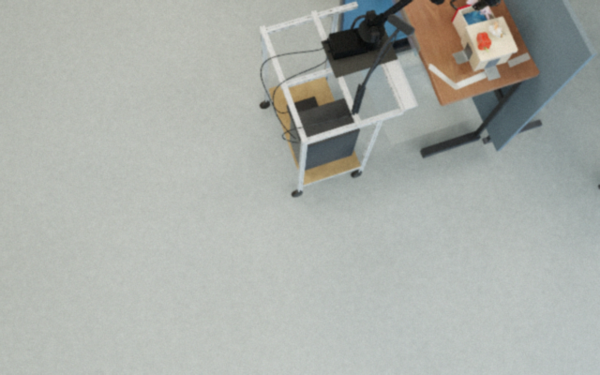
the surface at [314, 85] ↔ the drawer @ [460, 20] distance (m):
0.8
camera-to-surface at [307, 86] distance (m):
2.9
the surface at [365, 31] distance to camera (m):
2.2
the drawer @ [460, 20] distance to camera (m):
2.3
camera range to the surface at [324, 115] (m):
2.5
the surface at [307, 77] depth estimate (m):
2.3
